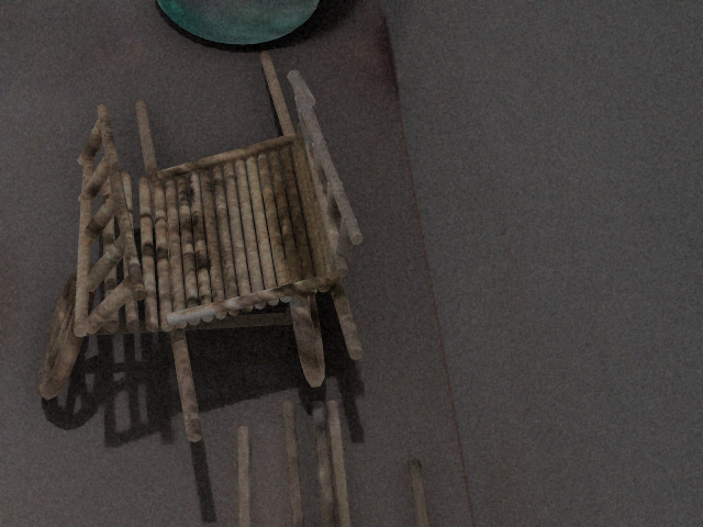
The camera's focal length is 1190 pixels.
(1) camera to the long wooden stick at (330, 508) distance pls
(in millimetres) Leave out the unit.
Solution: 298
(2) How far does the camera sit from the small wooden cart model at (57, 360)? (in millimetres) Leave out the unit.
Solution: 292
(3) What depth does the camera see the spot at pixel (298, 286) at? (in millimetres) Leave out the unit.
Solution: 292
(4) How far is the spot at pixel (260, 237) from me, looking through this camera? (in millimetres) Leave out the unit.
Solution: 313
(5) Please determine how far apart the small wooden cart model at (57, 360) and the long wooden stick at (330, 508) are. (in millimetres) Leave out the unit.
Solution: 77
